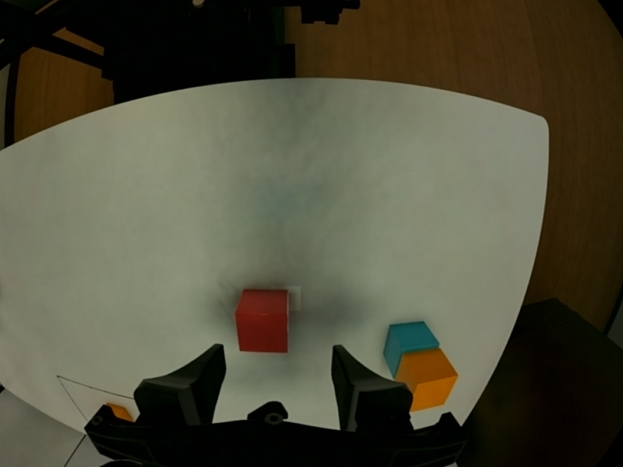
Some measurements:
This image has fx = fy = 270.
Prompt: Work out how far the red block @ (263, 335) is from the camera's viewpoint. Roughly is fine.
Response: 8 inches

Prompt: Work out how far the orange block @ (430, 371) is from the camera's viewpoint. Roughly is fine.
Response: 7 inches

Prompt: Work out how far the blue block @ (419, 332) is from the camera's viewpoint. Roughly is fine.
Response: 9 inches

